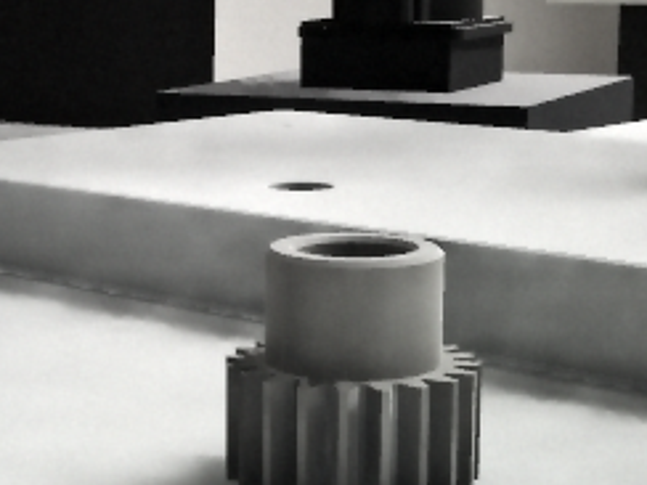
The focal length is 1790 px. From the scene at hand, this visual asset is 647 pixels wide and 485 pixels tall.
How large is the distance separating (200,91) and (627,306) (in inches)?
18.86

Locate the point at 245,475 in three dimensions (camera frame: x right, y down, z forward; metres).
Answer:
(-0.007, 0.020, 0.154)

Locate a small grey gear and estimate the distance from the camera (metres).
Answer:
[364, 425], 0.151 metres

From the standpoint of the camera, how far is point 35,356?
204mm

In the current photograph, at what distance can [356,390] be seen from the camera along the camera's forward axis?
0.490 feet

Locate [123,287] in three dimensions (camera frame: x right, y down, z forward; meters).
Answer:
(-0.027, 0.006, 0.239)

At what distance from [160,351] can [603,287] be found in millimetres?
51

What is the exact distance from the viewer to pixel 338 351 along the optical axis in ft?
0.495

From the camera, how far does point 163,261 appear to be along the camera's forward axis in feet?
0.766

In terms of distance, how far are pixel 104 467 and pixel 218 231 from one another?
0.227 ft

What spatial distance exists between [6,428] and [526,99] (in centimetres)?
47.0

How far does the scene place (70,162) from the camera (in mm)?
271

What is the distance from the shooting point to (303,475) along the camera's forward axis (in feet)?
0.491

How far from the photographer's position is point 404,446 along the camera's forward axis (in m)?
0.151

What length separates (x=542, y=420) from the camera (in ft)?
0.590
